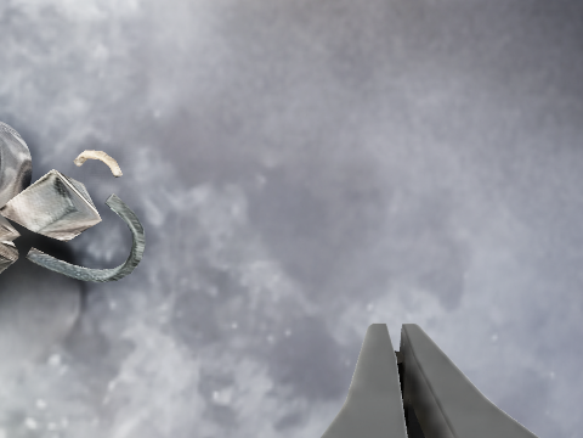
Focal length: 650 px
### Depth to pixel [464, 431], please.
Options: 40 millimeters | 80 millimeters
80 millimeters

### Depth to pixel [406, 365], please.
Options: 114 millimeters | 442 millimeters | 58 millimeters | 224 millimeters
114 millimeters

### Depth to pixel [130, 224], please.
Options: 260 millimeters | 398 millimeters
260 millimeters

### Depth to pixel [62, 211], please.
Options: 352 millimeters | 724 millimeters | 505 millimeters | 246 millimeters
246 millimeters

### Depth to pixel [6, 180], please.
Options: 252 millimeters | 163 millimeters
252 millimeters

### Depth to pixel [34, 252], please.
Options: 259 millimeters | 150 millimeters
259 millimeters

